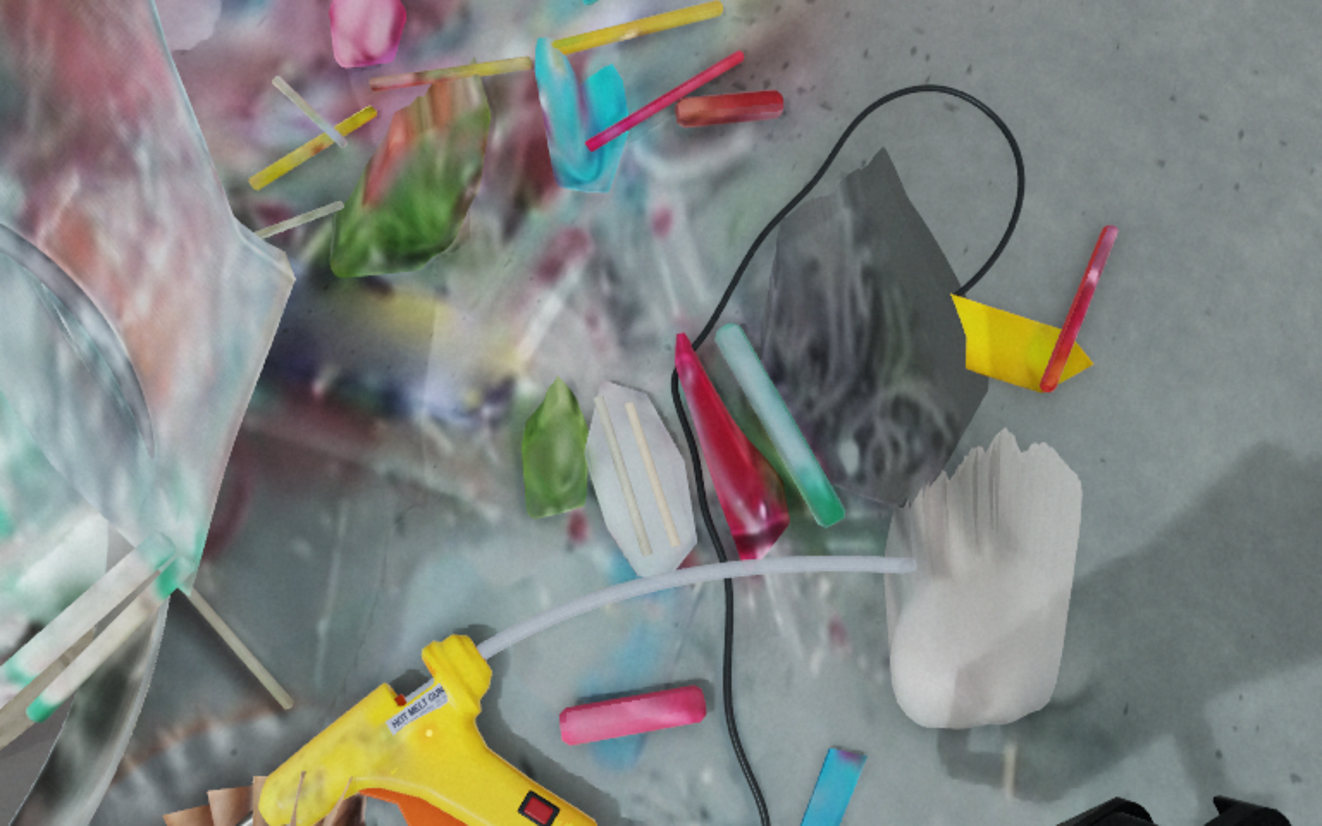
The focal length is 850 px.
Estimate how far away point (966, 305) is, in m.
0.455
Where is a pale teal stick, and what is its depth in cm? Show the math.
Location: (785, 432)
Edges: (723, 327), (835, 523)
Apparent size = sqrt((835 - 723)^2 + (523 - 327)^2) = 226 px
Physical size ≈ 11.1 cm
Depth = focal length * physical size / apparent size = 850 * 11.1 / 226 = 41.7 cm
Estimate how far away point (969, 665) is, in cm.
36.8
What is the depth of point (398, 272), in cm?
43.0
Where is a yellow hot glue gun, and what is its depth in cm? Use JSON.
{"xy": [429, 749], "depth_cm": 34.6}
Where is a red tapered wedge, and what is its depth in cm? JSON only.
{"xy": [753, 518], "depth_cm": 40.3}
